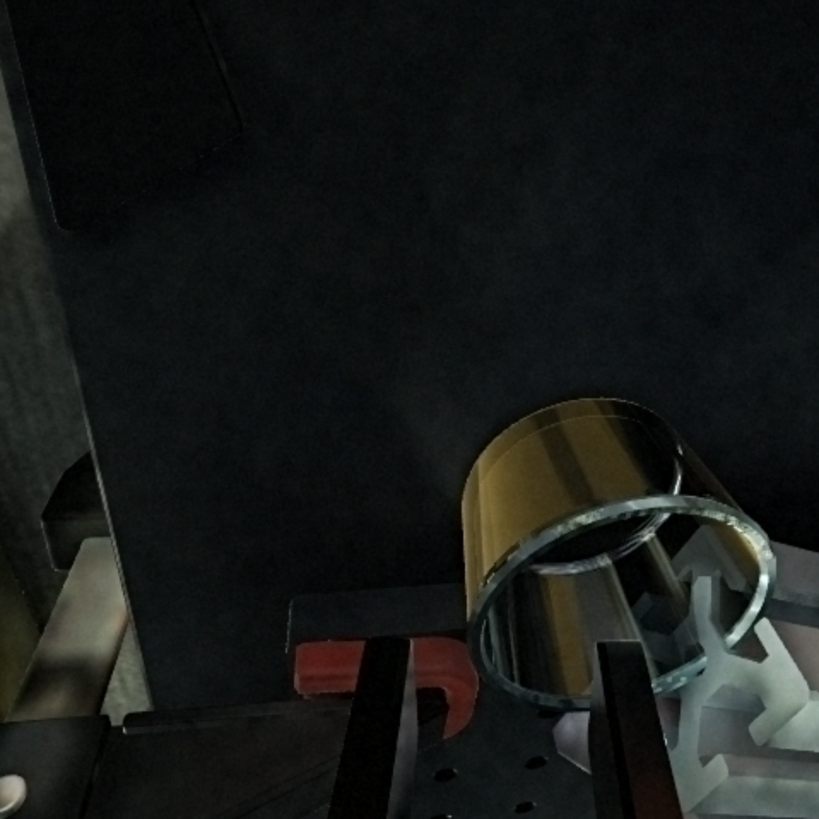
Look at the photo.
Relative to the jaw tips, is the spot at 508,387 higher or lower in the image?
The spot at 508,387 is higher in the image.

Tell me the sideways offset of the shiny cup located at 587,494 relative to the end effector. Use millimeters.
Compared with the fingertips, the shiny cup located at 587,494 sits off to the side by 14 mm to the right.

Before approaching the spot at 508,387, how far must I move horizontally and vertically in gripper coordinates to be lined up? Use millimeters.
In the gripper frame, pointing the fingers straight at the spot at 508,387 calls for a shift of 2 mm to the right and 30 mm up.

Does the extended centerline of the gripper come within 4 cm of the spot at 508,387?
Yes.

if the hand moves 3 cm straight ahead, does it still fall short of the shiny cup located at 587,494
No.

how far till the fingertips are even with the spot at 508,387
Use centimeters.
The gripper's remaining advance to be level with the spot at 508,387 is 4.2 cm.

